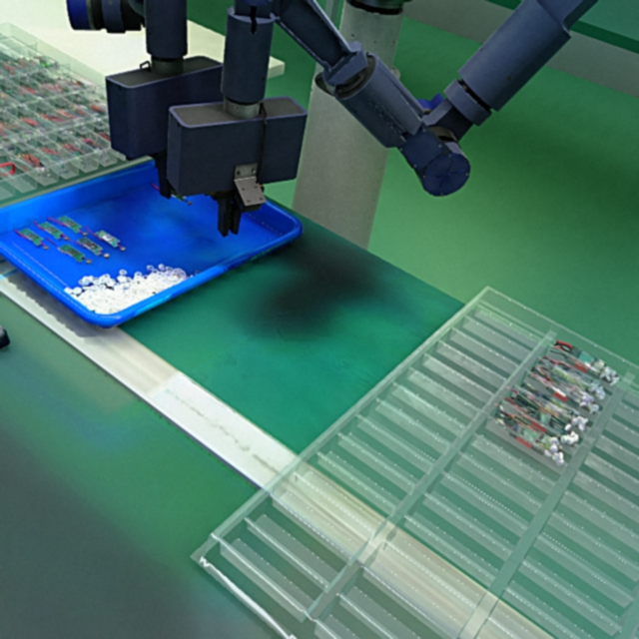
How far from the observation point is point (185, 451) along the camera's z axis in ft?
2.125

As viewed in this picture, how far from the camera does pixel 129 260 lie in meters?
0.842

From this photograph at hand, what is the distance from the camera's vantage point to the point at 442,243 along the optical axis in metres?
2.453

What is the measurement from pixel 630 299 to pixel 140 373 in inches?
81.79

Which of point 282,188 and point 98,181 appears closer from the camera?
point 98,181

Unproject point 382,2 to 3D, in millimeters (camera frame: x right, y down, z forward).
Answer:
(100, -499, 1101)

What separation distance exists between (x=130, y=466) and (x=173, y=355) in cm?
14.4

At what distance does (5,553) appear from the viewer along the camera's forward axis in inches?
21.42

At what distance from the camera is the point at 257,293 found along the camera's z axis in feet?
2.750

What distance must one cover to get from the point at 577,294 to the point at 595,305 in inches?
2.71

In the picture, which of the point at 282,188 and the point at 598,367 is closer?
the point at 598,367

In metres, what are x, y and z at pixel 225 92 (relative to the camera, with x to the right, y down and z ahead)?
(-0.097, -0.234, 0.723)

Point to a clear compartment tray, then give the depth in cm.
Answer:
[71,173], 95.2 cm

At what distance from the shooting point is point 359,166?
1245mm

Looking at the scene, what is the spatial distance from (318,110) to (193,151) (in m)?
0.537

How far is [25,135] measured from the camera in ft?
3.301

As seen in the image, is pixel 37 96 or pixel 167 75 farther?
pixel 37 96

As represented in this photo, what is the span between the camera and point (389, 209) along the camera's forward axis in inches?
101.48
